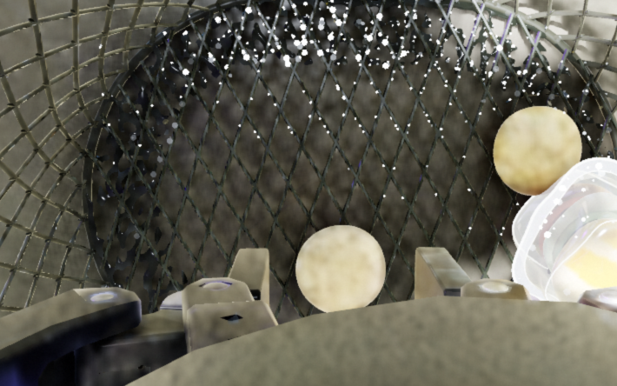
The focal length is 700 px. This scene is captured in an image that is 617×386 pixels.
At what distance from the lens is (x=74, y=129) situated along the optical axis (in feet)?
0.63

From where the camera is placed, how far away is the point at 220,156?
0.630 feet

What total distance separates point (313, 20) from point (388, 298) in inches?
3.12

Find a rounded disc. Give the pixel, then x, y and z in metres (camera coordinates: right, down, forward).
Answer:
(542,156), at (0.060, -0.009, 0.180)

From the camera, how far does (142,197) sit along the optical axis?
0.635ft

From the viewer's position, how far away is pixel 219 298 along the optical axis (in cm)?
11.5

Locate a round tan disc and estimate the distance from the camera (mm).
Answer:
(358, 265), 183 mm

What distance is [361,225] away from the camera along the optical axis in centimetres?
19.5

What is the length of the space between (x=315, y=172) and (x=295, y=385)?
0.544ft

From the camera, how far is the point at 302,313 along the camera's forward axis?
7.82 inches

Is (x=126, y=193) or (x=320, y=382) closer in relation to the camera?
(x=320, y=382)

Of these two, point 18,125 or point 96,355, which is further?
point 18,125

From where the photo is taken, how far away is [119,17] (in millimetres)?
187

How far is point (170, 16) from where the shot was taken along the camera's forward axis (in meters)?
0.19

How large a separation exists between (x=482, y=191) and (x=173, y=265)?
3.44 inches

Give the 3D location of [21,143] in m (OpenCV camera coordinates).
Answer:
(-0.078, -0.013, 0.191)

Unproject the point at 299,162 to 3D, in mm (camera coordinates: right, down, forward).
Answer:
(-2, -8, 193)

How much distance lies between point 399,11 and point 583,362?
169mm

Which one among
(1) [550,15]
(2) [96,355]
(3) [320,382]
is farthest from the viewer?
(1) [550,15]
